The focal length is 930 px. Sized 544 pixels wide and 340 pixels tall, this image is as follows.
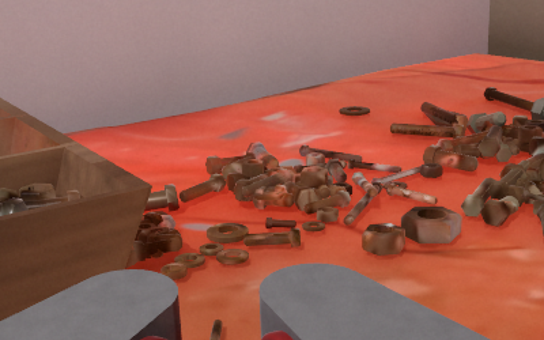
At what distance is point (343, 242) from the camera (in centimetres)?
38.6

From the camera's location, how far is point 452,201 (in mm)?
432

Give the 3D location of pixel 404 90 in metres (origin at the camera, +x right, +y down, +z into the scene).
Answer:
(0.095, -0.057, 0.662)

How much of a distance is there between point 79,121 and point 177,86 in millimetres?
74

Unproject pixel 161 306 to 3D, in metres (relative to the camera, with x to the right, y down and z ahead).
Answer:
(-0.019, 0.023, 0.154)

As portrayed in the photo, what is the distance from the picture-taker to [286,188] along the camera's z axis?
43.2cm

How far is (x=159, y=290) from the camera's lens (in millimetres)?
160

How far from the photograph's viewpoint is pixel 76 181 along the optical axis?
354mm

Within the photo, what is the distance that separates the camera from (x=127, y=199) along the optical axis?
0.31 meters

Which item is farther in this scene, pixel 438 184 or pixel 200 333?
pixel 438 184

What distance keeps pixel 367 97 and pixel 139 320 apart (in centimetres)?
50.7

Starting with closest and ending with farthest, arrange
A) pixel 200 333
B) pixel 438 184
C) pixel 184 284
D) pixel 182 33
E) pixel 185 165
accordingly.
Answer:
pixel 200 333 → pixel 184 284 → pixel 438 184 → pixel 185 165 → pixel 182 33

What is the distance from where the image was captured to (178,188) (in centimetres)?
46.2

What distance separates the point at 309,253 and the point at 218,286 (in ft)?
0.15

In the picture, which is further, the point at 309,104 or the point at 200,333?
the point at 309,104

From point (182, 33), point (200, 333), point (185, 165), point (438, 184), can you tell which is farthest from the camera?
point (182, 33)

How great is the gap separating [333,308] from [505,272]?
0.707 feet

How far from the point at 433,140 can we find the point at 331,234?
0.16 meters

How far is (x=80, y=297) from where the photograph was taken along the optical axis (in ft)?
0.52

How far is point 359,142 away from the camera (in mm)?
537

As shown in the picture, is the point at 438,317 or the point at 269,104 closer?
the point at 438,317

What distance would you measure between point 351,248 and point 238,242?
0.05 m

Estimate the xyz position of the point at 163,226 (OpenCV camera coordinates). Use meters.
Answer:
(-0.045, 0.023, 0.382)
